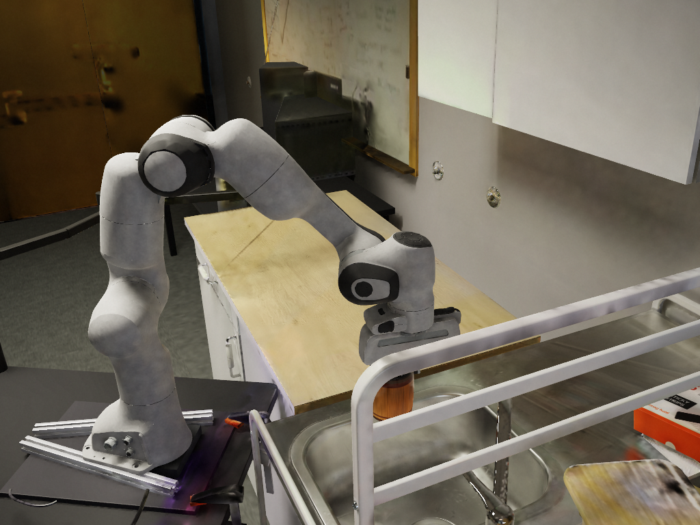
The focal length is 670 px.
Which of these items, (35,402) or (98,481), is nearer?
(98,481)

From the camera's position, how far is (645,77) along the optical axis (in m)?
1.299

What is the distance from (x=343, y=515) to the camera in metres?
1.366

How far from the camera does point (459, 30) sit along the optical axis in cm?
180.7

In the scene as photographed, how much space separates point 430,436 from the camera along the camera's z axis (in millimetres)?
1508

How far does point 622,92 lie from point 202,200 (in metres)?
1.142

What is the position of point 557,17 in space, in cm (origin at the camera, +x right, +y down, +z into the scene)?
(45.7, -54.0, 147.3)

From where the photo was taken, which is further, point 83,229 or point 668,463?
point 83,229

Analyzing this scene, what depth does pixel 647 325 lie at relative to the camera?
1712mm

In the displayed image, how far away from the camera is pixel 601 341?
1.648 metres

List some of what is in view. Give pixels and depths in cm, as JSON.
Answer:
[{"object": "wall cabinet door", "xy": [454, 48], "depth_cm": 184.9}, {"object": "chrome faucet", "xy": [478, 487], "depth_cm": 107.3}]

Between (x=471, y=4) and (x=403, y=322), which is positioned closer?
(x=403, y=322)

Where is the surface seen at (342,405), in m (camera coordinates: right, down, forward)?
(-0.017, 0.309, 1.445)

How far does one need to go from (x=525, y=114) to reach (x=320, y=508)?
1.042 m

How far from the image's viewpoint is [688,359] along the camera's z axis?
1.568m

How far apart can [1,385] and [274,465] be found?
0.847m

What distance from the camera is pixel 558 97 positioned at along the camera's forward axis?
60.05 inches

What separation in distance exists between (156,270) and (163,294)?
61 millimetres
